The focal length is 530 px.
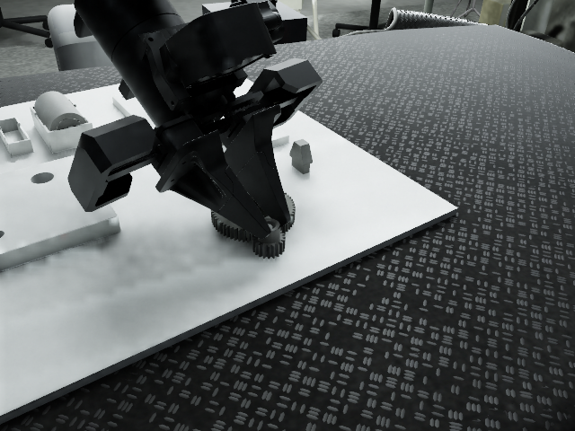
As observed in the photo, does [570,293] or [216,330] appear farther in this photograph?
[570,293]

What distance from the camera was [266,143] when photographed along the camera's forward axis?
358 millimetres

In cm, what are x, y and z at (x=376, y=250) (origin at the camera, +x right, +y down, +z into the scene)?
(6.4, 2.5, 38.0)

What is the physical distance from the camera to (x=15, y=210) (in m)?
0.38

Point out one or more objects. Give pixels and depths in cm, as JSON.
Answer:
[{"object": "thick gray cylinder", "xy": [63, 112], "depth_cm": 46.3}, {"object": "gray peg", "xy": [298, 152], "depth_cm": 44.4}]

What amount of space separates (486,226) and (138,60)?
279 millimetres

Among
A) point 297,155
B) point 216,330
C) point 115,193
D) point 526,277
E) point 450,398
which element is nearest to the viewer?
point 450,398

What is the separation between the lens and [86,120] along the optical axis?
1.585ft

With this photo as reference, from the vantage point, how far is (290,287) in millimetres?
341

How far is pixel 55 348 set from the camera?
29.2 cm

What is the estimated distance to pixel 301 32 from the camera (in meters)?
0.90

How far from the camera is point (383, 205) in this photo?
416mm

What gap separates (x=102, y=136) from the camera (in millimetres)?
285

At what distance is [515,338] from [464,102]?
35.8 cm

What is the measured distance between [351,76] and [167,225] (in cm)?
36.8

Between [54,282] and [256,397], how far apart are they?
0.504 ft

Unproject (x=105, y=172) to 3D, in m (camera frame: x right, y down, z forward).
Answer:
(-0.098, -0.023, 0.284)

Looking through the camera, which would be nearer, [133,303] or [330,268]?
[133,303]
